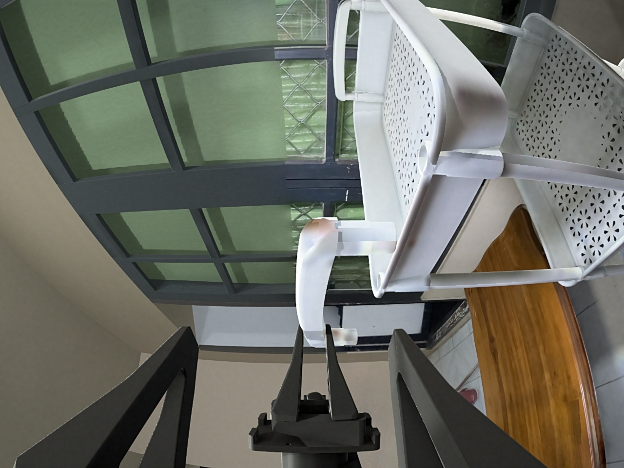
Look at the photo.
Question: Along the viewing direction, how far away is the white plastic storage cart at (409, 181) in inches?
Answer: Roughly 15.5 inches.

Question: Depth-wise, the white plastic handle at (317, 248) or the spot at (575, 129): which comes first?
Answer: The white plastic handle at (317, 248), I think.

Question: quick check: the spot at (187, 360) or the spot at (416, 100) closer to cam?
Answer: The nearer one is the spot at (187, 360).

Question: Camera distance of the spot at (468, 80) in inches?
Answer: It's 6.4 inches away.

